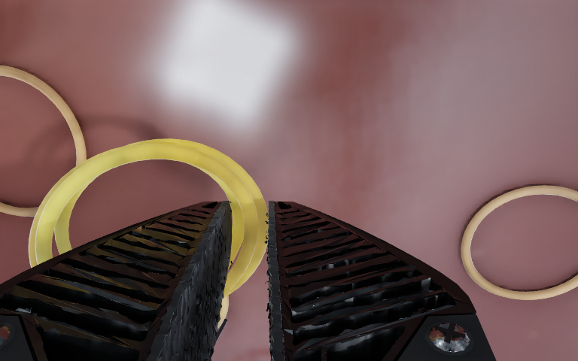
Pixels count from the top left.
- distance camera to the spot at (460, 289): 7.4 centimeters
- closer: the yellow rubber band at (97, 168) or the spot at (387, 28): The yellow rubber band at (97, 168)
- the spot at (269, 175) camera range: 17.2 centimeters
